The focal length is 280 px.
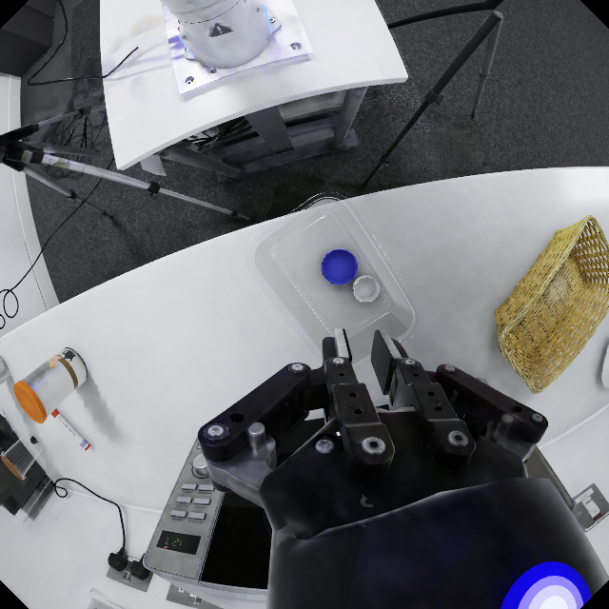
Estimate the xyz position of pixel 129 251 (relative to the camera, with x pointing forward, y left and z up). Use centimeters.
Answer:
(123.3, 88.7, 26.8)

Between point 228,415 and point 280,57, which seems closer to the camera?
point 228,415

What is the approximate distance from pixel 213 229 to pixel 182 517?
3.743 feet

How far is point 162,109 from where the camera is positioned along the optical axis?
1.325ft

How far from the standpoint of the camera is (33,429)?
1.647 ft

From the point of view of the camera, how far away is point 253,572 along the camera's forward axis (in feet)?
0.570

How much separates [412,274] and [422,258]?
0.076 ft

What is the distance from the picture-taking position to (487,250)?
11.85 inches

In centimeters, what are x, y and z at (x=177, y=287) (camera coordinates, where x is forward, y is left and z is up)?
(33.5, 16.1, 2.1)

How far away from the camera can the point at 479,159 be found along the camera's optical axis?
1.016 metres

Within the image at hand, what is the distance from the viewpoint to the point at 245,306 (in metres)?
0.339

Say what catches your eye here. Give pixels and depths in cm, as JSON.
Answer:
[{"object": "wicker basket", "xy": [540, 279], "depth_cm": 26.0}, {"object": "blue cap", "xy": [332, 265], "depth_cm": 31.3}, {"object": "white cap", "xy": [365, 291], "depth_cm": 32.2}, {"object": "canister", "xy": [74, 369], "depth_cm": 36.0}, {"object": "double wall socket", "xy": [130, 559], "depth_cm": 39.2}]

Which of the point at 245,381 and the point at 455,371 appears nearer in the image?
the point at 455,371

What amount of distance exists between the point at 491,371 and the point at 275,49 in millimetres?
647

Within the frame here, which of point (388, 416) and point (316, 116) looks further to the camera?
point (316, 116)

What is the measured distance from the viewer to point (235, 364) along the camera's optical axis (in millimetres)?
368

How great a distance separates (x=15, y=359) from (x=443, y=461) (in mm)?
809

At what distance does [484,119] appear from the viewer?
0.942m
